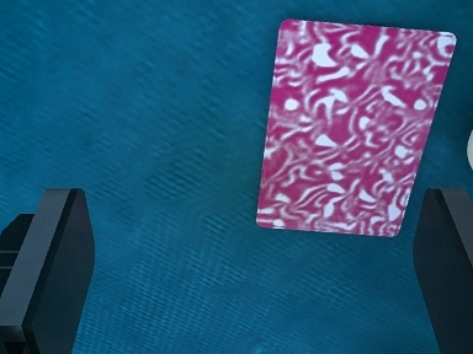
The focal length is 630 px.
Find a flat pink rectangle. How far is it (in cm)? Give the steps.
Position in the image: (351, 173)
Opposite edges: (268, 119), (427, 137)
Apparent size = √((427 − 268)² + (137 − 119)²) = 160 px
Actual size ≈ 5.7 cm
Distance = focal length × actual size ÷ apparent size = 630 × 5.7 ÷ 160 = 22.4 cm
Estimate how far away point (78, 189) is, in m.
0.124
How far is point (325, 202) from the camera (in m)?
0.241
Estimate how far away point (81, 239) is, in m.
0.127
